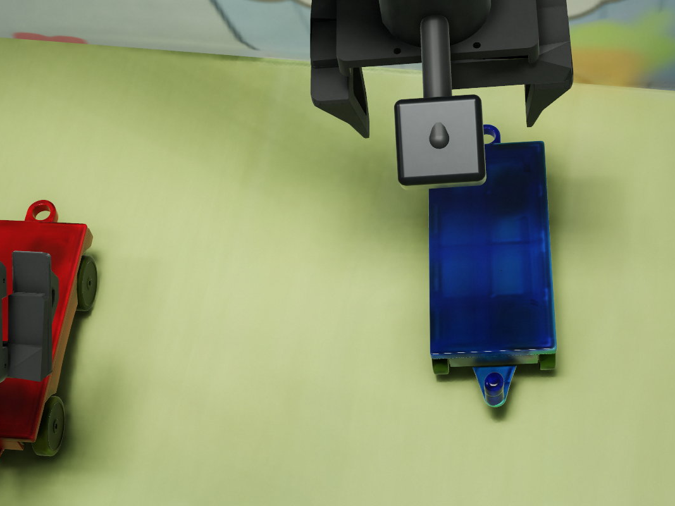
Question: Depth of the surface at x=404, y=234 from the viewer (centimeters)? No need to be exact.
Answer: ~99 cm

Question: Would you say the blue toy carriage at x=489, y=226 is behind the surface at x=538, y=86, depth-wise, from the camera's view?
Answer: yep

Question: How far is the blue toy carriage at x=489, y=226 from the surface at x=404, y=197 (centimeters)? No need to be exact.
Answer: ~9 cm

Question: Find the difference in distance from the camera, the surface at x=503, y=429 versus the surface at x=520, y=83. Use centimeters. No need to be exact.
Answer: ~13 cm

